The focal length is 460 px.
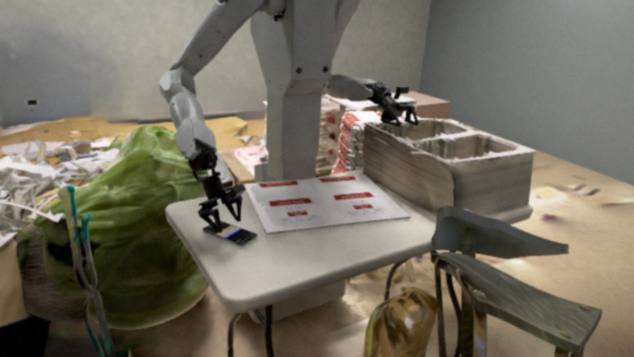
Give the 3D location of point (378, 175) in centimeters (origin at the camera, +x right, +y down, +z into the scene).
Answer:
(25.1, -1.4, 185.1)

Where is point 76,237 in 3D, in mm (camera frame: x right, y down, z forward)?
(-777, 191, 1475)

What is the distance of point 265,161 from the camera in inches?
88.32

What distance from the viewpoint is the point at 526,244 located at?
1.493 m

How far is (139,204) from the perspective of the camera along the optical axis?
165.6 cm

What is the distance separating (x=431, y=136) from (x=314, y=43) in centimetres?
69.7

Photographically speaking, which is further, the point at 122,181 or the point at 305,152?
the point at 305,152

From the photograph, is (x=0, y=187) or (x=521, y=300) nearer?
(x=521, y=300)

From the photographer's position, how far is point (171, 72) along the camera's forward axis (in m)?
1.615

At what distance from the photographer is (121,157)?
5.819 ft

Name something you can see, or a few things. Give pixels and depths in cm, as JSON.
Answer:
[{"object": "grey side chair", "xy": [493, 240], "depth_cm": 151.3}, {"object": "shiny golden-brown sack", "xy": [412, 325], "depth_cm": 127.5}, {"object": "black smartphone", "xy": [227, 233], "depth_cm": 139.8}]

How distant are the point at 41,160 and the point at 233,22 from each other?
1063 mm

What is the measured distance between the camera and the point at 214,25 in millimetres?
1622

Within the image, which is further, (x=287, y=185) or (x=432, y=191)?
(x=287, y=185)

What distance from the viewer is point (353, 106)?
275.0cm

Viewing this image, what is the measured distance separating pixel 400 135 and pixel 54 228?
1.399 metres

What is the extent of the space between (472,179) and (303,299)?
0.994 metres

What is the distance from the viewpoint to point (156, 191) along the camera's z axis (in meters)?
1.698
